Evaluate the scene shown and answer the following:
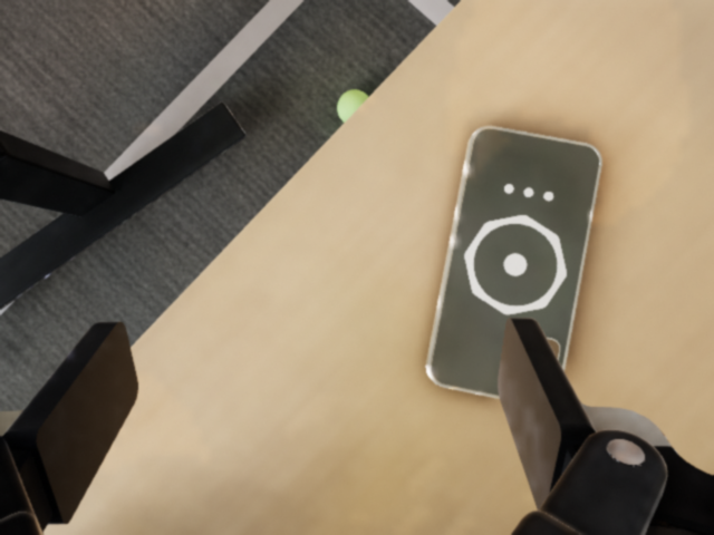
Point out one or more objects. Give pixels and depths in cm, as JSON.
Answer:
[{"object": "grey phone", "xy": [503, 225], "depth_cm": 30.6}]

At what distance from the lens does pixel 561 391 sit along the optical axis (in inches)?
3.89

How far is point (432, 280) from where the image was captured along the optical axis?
0.317 metres

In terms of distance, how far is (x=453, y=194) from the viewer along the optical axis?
31.8 centimetres

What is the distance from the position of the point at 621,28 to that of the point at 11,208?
1119 mm

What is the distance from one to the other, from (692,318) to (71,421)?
319 millimetres

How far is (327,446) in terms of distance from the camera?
315 millimetres

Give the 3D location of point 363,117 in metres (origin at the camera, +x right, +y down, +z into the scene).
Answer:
(0.004, -0.088, 0.322)

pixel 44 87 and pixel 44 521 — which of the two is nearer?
pixel 44 521

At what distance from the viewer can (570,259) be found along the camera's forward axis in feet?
0.995

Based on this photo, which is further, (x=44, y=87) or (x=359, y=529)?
(x=44, y=87)

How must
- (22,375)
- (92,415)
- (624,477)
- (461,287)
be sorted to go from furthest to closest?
1. (22,375)
2. (461,287)
3. (92,415)
4. (624,477)

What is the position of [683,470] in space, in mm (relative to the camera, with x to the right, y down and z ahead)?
(51, 32, 86)

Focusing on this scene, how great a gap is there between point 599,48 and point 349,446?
27.1 cm

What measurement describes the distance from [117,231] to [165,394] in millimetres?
836

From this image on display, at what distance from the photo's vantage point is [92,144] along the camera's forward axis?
1.074 meters

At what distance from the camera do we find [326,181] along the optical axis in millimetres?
321

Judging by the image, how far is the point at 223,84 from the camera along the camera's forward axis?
106.9 cm
